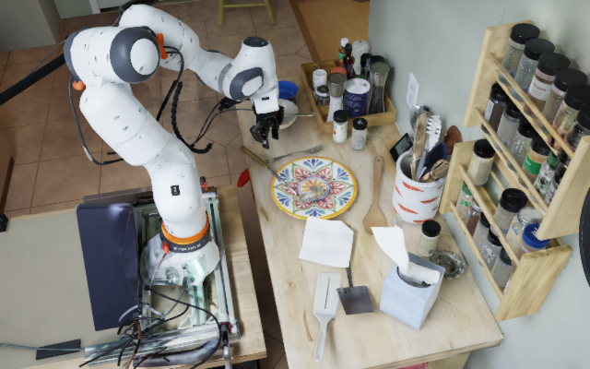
Tell me the distance from the viewpoint to the white napkin at (324, 238). Reply in plain English.
=> I'd say 153.5cm.
Could you check which is nearer to the camera, the surface at (172, 173) or the colorful floral plate at (334, 184)? Reply in plain English.
=> The surface at (172, 173) is closer.
Work out how far the surface at (539, 142) is from the camera's viewpoint. Reply in plain English.
=> About 92.4cm.
